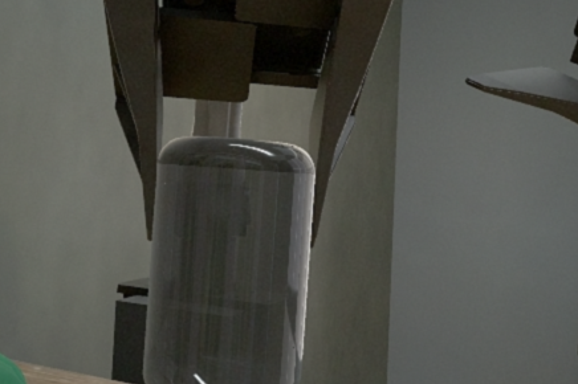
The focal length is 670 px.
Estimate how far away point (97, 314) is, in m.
1.30
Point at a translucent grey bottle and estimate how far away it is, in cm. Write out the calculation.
Position in the image: (215, 359)
Edge pixels: (149, 273), (307, 282)
Apparent span = √((307 - 149)² + (282 - 273)²) = 158 px
Physical span ≈ 6.0 cm
Distance = focal length · physical span / apparent span = 670 · 6.0 / 158 = 25.4 cm
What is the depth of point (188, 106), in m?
1.56
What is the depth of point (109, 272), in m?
1.33
